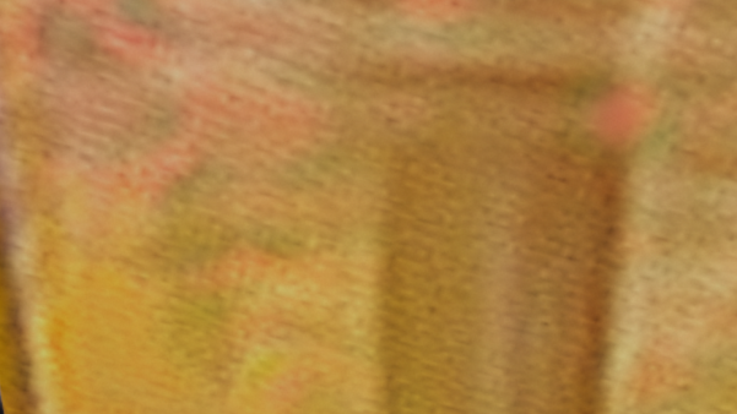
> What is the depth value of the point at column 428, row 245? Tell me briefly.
Approximately 4 in.
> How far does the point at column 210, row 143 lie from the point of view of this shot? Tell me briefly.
4 in or so.
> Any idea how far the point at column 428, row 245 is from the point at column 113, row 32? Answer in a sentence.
My estimate is 1 in.
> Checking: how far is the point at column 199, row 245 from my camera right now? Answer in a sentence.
I'd estimate 4 in.
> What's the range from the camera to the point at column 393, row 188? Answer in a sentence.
The point at column 393, row 188 sits about 4 in away.
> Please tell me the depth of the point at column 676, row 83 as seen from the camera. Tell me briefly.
About 4 in from the camera.
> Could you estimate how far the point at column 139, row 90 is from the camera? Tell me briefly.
About 4 in from the camera.
